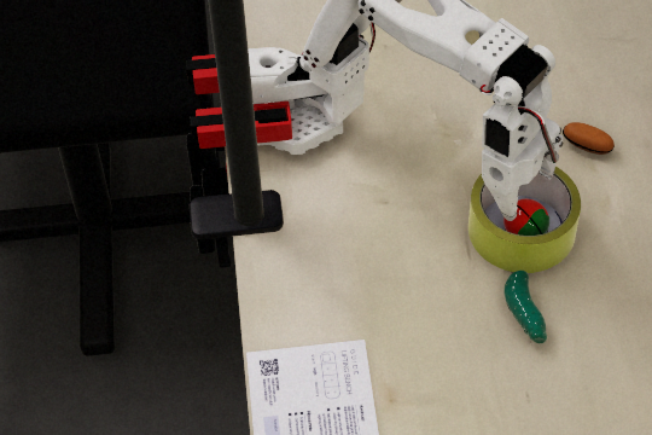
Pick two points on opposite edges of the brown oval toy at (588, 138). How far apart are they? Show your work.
True size ≈ 5.0 cm
Opposite edges: (564, 128), (613, 148)
Apparent size = √((613 - 564)² + (148 - 128)²) = 53 px
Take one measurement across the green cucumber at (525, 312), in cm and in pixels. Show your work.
True size ≈ 6.6 cm
Opposite edges: (511, 273), (536, 343)
Apparent size = √((536 - 511)² + (343 - 273)²) = 74 px
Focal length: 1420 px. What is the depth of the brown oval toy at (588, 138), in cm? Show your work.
Distance from the camera = focal length · true size / apparent size = 1420 · 5.0 / 53 = 134.0 cm
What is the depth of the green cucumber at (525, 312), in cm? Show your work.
Distance from the camera = focal length · true size / apparent size = 1420 · 6.6 / 74 = 126.6 cm
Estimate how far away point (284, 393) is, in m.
1.197
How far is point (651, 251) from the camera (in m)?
1.293
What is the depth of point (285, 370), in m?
1.211
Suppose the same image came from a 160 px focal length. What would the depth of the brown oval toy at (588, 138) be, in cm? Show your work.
Distance from the camera = focal length · true size / apparent size = 160 · 5.0 / 53 = 15.1 cm
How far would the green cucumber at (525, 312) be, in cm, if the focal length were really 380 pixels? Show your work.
Distance from the camera = focal length · true size / apparent size = 380 · 6.6 / 74 = 33.9 cm
